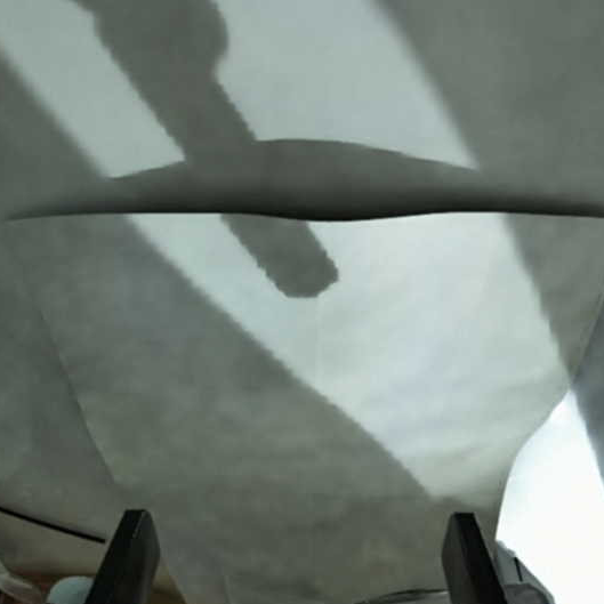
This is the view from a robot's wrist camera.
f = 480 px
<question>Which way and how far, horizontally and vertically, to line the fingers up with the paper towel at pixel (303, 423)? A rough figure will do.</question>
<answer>Right by 0 cm / up by 1 cm.</answer>
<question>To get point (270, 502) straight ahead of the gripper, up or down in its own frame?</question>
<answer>Down.</answer>
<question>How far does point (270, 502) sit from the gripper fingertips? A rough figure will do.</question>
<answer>7 cm.</answer>
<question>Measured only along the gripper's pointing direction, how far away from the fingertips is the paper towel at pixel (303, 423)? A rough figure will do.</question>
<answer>3 cm.</answer>
